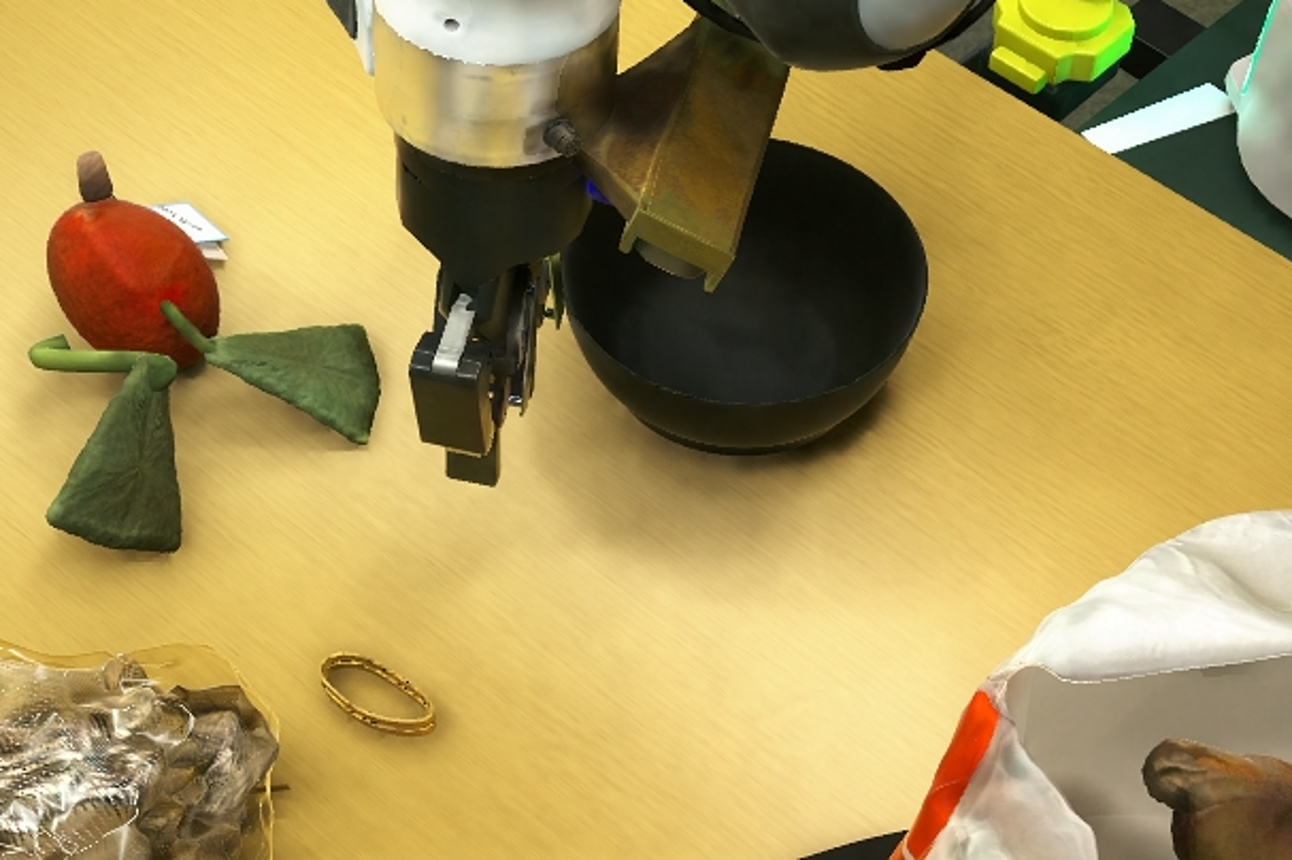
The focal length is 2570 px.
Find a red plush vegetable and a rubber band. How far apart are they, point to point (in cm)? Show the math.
Red plush vegetable: pixel (137, 307), depth ≈ 115.0 cm
Rubber band: pixel (405, 724), depth ≈ 107.0 cm
Offset in the image plane ≈ 21.7 cm
Depth offset = 115.0 - 107.0 = 8.0 cm
Straight-line distance = sqrt(offset in the image plane^2 + depth offset^2) = sqrt(21.7^2 + 8.0^2) = 23.1 cm
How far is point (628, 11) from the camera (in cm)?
138.9
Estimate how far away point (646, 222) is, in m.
0.89
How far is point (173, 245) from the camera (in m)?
1.16
